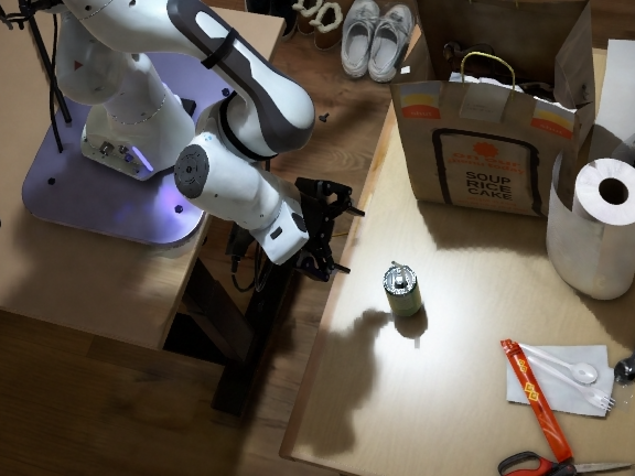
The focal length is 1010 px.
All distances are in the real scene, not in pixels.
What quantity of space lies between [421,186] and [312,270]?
0.36 m

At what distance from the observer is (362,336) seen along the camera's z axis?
5.718ft

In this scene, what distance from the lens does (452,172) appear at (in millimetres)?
1699

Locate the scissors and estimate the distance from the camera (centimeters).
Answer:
(540,469), 158.4 centimeters

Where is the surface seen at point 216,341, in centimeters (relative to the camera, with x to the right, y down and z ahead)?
(-23.7, 24.2, 236.3)

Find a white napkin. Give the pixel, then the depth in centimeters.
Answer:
[563, 391], 163.7 centimeters

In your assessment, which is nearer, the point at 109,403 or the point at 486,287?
the point at 486,287

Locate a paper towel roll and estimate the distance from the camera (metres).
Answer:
[596,270], 1.596 metres

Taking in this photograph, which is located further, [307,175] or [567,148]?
[307,175]

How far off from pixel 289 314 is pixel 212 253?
28.9 centimetres

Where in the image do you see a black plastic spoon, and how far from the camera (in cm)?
(625,371), 163.3 cm

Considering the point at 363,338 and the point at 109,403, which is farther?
the point at 109,403

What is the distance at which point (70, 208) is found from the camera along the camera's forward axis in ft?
6.23

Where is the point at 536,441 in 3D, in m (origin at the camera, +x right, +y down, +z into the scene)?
(0.352, 0.327, 1.613)

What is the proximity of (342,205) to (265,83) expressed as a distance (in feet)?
0.94

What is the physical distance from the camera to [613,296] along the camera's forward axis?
5.517 feet

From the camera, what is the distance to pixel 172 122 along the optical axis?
1825mm

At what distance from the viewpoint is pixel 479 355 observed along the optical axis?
1691 millimetres

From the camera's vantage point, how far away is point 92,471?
2531 mm

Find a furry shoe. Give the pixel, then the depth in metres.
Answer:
[325, 20], 2.949 metres

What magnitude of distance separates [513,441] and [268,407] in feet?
3.30

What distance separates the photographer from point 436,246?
1.79 metres
